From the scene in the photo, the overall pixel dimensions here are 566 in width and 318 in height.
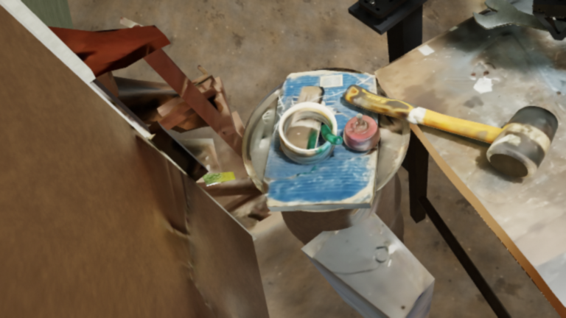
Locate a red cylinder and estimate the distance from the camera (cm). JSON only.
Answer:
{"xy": [368, 138], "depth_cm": 66.5}

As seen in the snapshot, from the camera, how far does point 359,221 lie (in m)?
0.792

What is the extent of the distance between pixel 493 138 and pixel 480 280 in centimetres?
59.0

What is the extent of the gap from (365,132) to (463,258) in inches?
24.03

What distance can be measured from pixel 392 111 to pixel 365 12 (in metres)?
0.272

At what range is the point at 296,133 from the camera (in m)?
0.731

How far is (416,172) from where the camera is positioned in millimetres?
1041

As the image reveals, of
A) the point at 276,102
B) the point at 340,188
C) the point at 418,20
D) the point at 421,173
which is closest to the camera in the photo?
the point at 340,188

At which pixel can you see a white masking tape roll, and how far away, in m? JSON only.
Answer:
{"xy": [306, 111], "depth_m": 0.716}

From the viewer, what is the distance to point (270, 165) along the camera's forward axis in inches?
28.63

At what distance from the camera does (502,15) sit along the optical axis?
65.3 cm

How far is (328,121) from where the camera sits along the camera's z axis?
0.703m

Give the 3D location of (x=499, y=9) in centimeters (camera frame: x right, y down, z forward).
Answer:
(35.6, -24.7, 66.1)

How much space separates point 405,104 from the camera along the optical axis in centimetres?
67.1

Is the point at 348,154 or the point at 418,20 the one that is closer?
the point at 348,154

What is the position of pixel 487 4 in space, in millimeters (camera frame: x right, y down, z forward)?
(341, -258, 671)

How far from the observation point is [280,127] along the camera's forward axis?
2.256 ft

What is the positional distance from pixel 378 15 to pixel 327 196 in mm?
376

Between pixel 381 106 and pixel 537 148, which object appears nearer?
pixel 537 148
